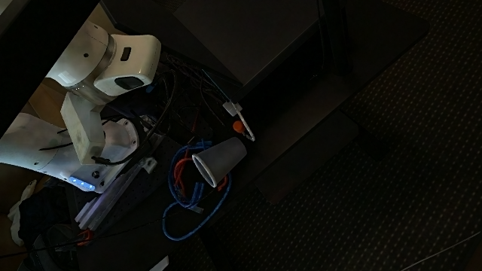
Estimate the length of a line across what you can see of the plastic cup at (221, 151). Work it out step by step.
Real size ≈ 11.8 cm
Edges: (201, 173), (236, 137)
Size in the image = √((236 - 201)² + (173 - 137)²) = 50 px
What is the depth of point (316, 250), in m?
1.12
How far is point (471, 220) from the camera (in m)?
0.96
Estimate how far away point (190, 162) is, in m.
0.69
